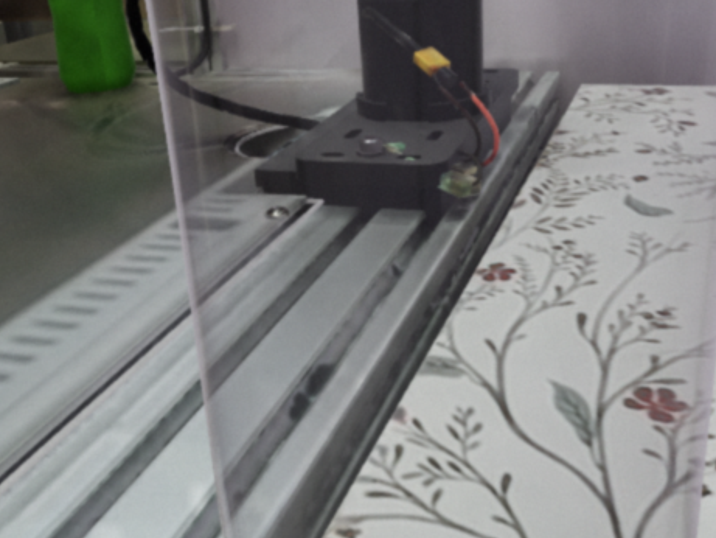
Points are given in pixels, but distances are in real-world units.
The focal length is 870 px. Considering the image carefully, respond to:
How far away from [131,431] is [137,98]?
44.1 cm

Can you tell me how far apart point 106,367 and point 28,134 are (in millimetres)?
342

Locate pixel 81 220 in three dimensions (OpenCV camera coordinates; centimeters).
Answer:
(-12.1, -2.1, 37.8)

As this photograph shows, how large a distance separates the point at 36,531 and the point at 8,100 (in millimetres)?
533

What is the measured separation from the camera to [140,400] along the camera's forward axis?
0.249 metres

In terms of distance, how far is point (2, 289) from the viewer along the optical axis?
0.311m

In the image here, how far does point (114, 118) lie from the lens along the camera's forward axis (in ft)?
1.872

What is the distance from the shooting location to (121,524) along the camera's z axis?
20.0 cm

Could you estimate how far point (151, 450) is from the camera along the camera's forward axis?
0.239 m

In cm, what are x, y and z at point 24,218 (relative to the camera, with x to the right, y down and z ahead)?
(-15.0, -2.3, 38.8)

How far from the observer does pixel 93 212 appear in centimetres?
38.7

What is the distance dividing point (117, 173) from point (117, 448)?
24.4 cm

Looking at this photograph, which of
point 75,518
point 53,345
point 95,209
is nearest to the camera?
point 75,518

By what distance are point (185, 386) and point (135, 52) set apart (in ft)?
2.030

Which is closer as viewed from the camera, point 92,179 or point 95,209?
point 95,209

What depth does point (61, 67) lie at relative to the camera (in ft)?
2.161

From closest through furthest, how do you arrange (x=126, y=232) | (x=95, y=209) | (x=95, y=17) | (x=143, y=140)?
(x=126, y=232) < (x=95, y=209) < (x=143, y=140) < (x=95, y=17)

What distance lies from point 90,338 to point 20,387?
0.101ft

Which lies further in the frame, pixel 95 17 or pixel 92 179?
pixel 95 17

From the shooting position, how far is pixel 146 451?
23.8 cm

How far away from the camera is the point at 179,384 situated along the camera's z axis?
10.08 inches

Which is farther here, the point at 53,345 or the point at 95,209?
the point at 95,209

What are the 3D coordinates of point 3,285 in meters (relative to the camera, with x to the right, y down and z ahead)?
(-0.129, 0.006, 0.315)
